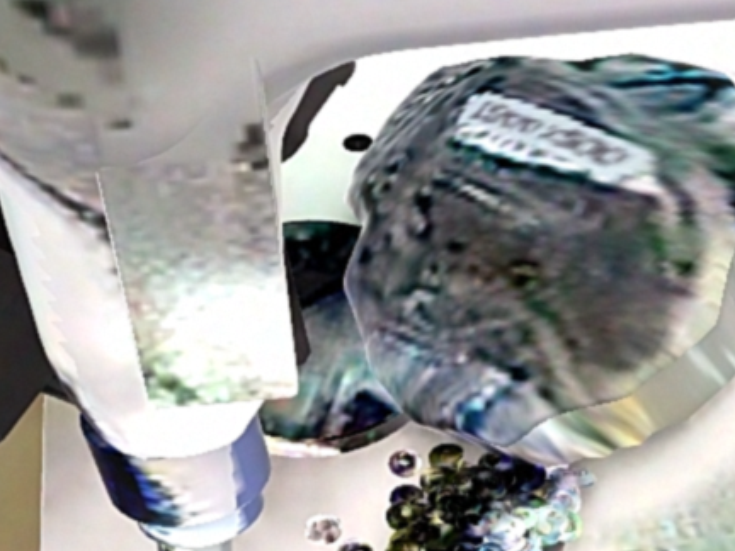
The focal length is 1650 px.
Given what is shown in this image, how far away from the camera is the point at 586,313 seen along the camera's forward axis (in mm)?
439

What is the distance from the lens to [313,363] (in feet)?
1.579

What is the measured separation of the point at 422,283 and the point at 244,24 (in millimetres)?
258

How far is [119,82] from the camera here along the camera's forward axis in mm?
203

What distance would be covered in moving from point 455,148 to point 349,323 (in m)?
0.061

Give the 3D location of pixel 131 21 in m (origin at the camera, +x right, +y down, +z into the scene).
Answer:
(-0.027, -0.030, 0.195)

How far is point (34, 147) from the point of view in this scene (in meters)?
0.214

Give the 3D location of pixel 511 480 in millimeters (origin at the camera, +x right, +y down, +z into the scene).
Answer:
(38, 55, 438)

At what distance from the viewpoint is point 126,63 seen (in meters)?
0.201

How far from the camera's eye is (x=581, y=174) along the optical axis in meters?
0.468

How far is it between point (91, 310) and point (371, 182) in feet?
0.821

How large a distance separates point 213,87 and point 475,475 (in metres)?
0.249

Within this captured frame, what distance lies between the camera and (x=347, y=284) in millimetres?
473

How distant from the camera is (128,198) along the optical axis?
222 mm

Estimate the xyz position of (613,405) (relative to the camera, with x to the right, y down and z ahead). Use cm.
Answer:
(6.4, 3.4, 42.8)

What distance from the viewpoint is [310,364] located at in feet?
1.578

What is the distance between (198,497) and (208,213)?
0.081 metres

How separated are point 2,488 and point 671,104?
0.431 m
